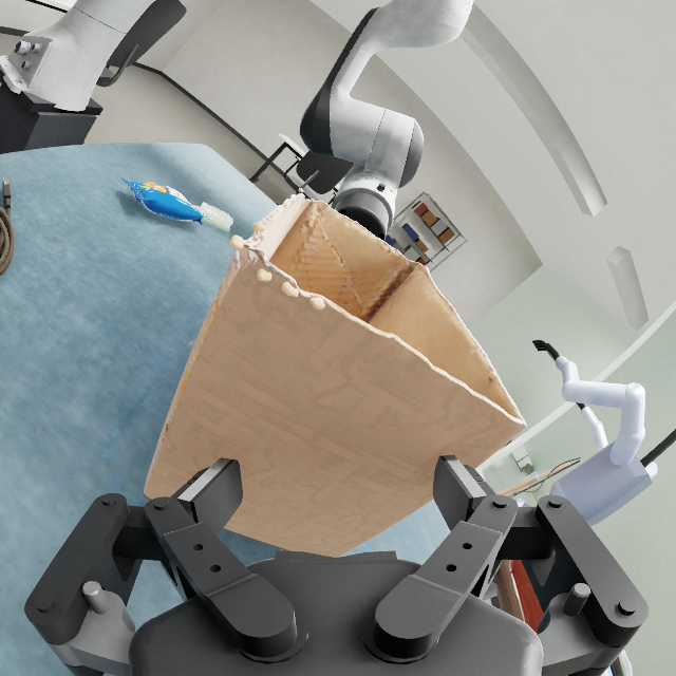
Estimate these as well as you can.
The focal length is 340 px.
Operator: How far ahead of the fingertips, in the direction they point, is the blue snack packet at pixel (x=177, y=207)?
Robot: ~9.4 inches
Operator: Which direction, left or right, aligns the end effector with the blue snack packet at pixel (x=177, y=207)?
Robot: Left
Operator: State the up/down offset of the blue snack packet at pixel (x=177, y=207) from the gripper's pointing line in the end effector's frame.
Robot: 7.5 inches up
